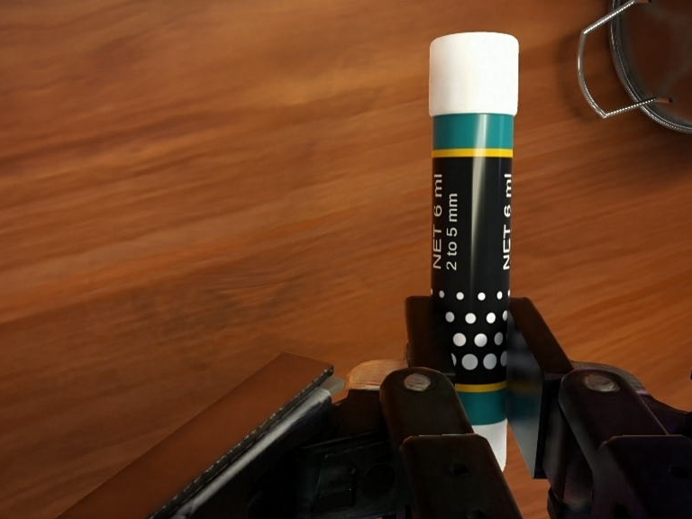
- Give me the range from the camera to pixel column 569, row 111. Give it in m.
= 0.279
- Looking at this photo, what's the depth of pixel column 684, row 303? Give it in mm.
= 322
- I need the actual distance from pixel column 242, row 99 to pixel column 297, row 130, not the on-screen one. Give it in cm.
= 2.0
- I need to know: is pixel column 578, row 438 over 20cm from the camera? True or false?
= false
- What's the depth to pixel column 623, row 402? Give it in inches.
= 4.8
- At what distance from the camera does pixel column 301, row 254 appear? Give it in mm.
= 263
